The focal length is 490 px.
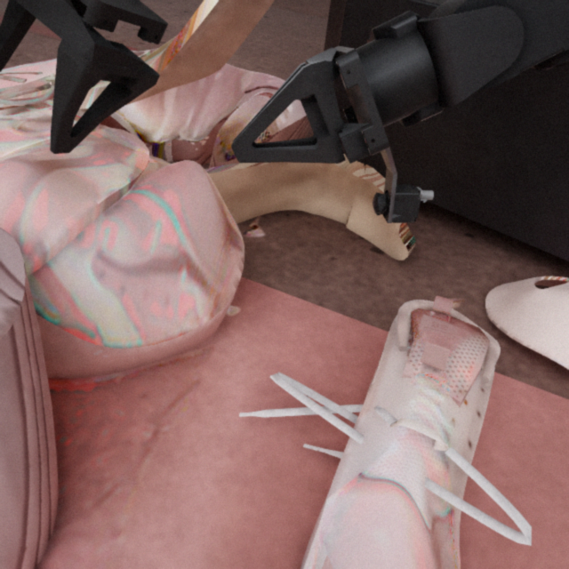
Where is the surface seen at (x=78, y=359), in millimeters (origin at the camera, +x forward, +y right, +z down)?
(380, -159, 58)

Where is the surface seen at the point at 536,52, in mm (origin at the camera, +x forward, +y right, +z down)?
(318, 163, -150)

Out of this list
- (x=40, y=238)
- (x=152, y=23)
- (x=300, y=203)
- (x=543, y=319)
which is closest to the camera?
(x=152, y=23)

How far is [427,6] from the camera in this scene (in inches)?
20.22

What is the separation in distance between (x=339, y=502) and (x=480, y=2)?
30.9 cm

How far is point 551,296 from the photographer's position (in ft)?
1.49

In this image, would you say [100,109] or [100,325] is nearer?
[100,109]

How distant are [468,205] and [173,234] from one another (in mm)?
374

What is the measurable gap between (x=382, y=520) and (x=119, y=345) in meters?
0.24

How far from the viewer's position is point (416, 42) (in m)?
0.32

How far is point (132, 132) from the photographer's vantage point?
2.101ft

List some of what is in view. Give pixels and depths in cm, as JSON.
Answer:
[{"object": "white shoelace", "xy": [276, 412], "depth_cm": 35.0}]

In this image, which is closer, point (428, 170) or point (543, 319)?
point (543, 319)

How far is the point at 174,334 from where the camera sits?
0.40m

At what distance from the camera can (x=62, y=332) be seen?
1.170 feet

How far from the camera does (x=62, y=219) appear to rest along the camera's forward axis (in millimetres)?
347

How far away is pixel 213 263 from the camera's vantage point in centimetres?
39.7

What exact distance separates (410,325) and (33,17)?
33.7 cm
